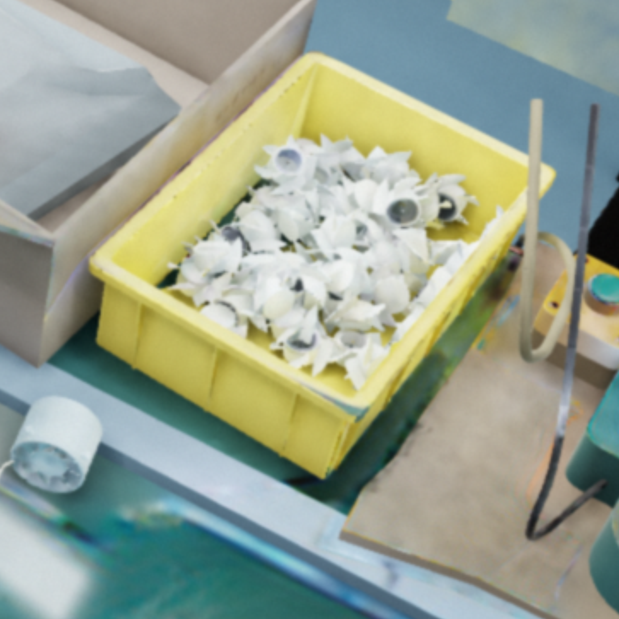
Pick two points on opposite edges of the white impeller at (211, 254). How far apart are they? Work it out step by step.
Physical size ≈ 4.3 cm
Edge pixels: (182, 260), (242, 248)
Size in the image = √((242 - 182)² + (260 - 248)²) = 61 px
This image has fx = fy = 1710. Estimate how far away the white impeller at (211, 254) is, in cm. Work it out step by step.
Depth = focal length × physical size / size in the image = 1710 × 4.3 / 61 = 120.5 cm
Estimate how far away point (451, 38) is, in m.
2.623
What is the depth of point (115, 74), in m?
1.284
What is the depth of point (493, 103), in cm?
253.6
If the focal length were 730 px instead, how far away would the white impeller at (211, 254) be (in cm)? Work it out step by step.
Depth = focal length × physical size / size in the image = 730 × 4.3 / 61 = 51.5 cm
